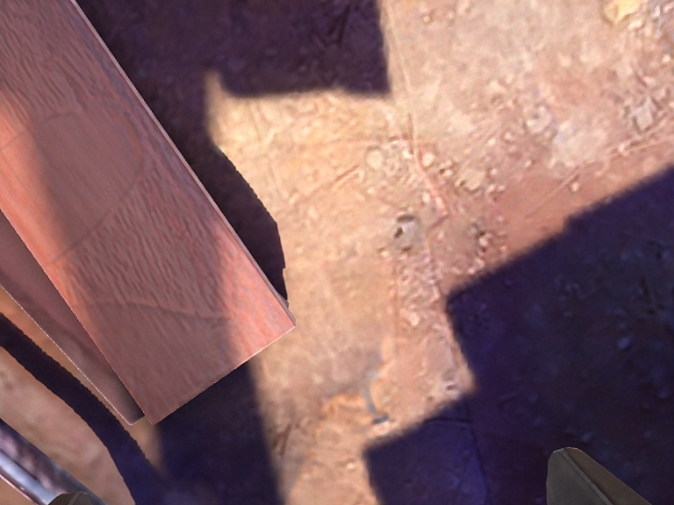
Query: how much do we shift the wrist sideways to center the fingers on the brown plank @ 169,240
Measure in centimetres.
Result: Left 5.1 centimetres.
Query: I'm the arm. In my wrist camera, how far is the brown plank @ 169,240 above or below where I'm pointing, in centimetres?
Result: Up 0.7 centimetres.
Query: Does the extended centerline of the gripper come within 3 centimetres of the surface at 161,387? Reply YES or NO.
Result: NO.
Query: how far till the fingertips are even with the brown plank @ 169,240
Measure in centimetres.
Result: 9.7 centimetres.
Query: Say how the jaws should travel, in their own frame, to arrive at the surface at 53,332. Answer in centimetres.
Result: Left 10.1 centimetres, down 3.1 centimetres, forward 9.7 centimetres.
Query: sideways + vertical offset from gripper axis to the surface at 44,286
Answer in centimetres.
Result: Left 10.4 centimetres, down 1.5 centimetres.
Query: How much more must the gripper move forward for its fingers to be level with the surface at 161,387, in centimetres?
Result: 7.1 centimetres.
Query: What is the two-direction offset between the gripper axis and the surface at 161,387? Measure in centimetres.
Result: Left 5.5 centimetres, down 3.8 centimetres.
